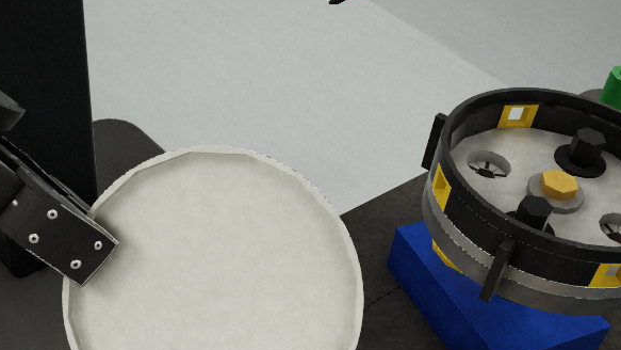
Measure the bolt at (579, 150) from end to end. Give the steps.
Real size: about 3.0 cm
Opposite edges: (579, 129), (579, 176)
Size in pixels = 176 - 129 = 47 px
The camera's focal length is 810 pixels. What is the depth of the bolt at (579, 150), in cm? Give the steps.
Distance from the camera = focal length * real size / size in pixels = 810 * 3.0 / 47 = 51.7 cm
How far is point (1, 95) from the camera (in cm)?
41.9
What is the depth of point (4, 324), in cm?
113.5
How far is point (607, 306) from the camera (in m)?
0.457
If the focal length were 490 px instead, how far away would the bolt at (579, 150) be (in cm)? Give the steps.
Distance from the camera = focal length * real size / size in pixels = 490 * 3.0 / 47 = 31.3 cm
